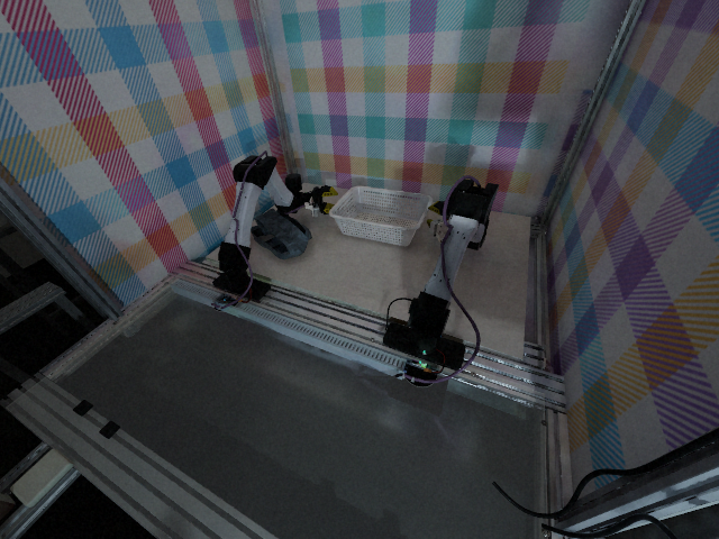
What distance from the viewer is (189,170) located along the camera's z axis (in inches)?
40.09

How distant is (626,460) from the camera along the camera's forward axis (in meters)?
0.415

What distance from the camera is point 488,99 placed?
1.030 m

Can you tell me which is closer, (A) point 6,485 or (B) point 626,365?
(B) point 626,365

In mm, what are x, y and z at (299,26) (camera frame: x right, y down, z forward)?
(-236, -948, 1115)

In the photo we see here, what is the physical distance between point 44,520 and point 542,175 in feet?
7.770

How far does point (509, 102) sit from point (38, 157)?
53.73 inches

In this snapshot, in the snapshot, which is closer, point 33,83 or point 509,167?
point 33,83

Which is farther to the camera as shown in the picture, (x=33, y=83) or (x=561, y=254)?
(x=561, y=254)

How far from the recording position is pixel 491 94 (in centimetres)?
101.9

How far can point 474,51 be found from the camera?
3.158ft

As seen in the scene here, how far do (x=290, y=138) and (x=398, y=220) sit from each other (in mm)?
719

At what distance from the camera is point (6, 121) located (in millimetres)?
608

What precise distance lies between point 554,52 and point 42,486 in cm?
165.7

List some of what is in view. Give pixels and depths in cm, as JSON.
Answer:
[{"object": "white plastic basket", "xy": [424, 206], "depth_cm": 117.1}]

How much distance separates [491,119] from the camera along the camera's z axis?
1.064m

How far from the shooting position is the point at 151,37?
0.821m

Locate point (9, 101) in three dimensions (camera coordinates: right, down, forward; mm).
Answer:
(-766, -369, 606)
